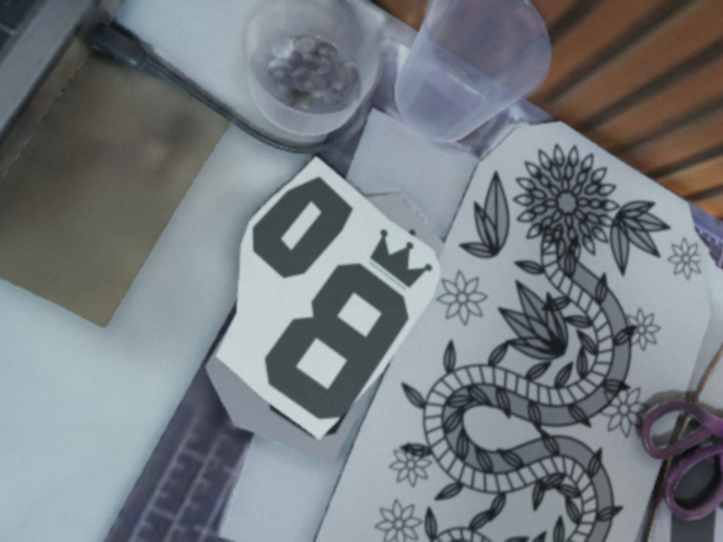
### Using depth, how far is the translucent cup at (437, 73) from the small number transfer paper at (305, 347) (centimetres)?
13.2 cm

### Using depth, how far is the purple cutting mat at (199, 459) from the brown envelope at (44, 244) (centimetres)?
11.3 cm

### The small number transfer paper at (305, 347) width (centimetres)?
8.8 cm

